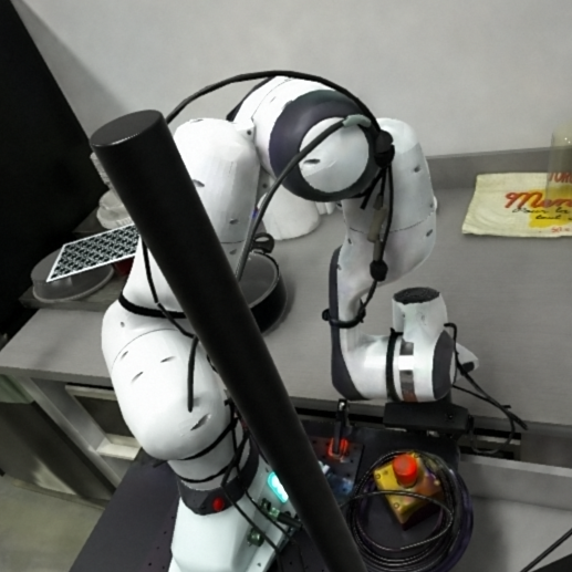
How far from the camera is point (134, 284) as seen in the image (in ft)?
1.89

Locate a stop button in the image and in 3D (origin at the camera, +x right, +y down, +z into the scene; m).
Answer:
[399, 469], at (0.165, 0.265, 0.756)

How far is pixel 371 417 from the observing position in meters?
1.18

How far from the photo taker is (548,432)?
2.977ft

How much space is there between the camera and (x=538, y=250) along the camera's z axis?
1221 mm

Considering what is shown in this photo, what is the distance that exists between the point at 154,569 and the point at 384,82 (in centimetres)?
122.5

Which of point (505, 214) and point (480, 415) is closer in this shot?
point (480, 415)

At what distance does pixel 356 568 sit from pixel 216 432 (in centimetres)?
26.1

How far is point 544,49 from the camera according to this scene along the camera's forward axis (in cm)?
121.1

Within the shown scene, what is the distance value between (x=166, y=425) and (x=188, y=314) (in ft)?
1.22

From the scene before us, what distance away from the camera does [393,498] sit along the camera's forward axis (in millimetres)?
771

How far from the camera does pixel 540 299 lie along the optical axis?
1.11m

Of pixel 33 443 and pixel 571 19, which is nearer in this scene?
pixel 571 19

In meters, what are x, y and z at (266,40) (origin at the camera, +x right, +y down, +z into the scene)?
(-0.053, -0.662, 1.430)

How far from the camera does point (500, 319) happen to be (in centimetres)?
109.6

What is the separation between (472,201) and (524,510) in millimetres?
786

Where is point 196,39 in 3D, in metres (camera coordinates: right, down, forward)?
(-0.250, -0.693, 1.498)

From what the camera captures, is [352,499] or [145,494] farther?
[145,494]
